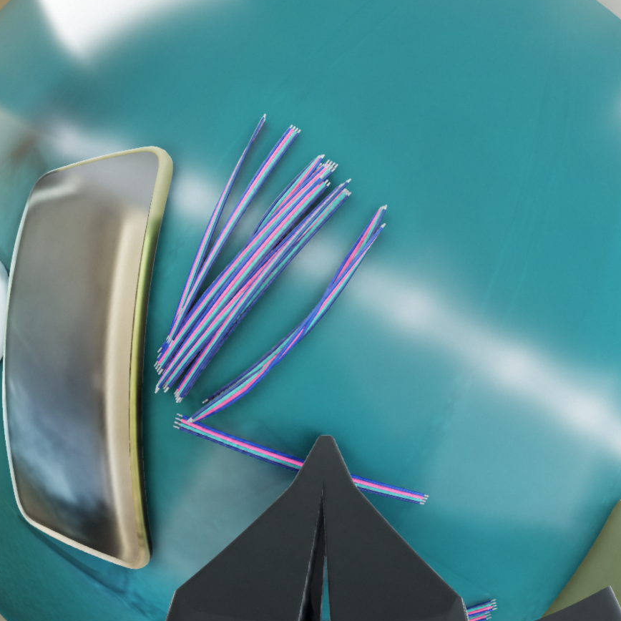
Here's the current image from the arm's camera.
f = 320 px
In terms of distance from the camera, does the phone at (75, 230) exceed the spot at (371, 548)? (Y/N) Y.
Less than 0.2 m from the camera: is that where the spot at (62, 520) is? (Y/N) Y.
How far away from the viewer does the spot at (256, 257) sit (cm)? Roughly 11 cm.
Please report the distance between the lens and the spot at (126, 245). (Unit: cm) Roughly 11 cm.
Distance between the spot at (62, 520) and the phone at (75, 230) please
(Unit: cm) Roughly 13 cm.
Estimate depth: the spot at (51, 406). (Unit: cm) Roughly 10 cm.
